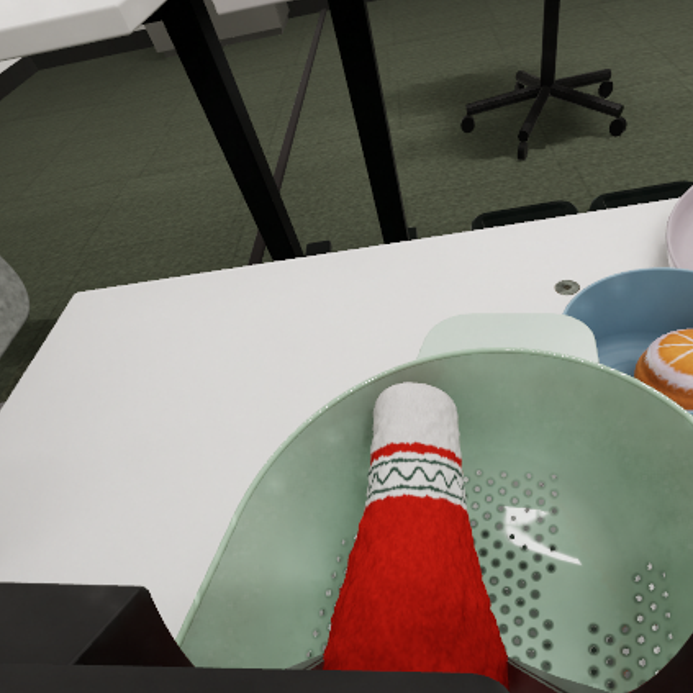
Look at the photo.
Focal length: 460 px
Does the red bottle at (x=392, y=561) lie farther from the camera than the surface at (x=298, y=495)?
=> No.
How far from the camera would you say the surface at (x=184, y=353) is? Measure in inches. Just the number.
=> 17
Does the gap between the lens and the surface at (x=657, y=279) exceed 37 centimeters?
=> No.
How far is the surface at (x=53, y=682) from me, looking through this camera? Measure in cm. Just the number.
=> 4
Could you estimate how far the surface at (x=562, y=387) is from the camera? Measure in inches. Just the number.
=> 7
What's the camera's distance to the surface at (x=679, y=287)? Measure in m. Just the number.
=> 0.26
